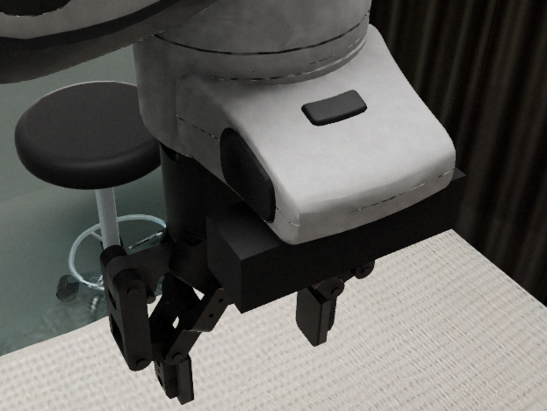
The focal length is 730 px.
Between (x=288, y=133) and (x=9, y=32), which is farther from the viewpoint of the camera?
(x=288, y=133)

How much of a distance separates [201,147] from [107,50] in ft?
0.20

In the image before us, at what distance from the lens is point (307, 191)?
0.715 ft

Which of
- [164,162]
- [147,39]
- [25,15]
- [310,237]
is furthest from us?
[164,162]

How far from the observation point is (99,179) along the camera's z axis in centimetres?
135.4

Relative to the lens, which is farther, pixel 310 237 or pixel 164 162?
pixel 164 162

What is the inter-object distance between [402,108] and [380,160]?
0.083 ft

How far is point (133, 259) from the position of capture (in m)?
0.31

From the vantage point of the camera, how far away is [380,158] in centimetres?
22.9

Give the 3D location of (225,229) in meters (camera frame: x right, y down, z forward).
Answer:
(-0.016, 0.008, 0.238)

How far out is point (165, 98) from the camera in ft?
0.84

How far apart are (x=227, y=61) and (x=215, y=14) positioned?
17 mm

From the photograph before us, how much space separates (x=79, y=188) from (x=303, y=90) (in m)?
1.19

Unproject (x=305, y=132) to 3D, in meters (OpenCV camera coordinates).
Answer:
(0.010, -0.023, 0.230)

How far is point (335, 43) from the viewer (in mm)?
242

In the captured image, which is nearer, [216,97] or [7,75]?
[7,75]

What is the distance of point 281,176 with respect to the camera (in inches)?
8.63

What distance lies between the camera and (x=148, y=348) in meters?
0.33

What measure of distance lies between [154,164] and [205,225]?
113.9 cm

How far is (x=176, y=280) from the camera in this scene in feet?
1.15

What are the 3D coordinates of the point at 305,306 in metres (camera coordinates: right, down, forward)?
(0.017, 0.055, 0.405)

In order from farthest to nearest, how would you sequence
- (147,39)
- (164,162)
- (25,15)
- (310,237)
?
(164,162), (147,39), (310,237), (25,15)

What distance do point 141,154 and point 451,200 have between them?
1.16 m
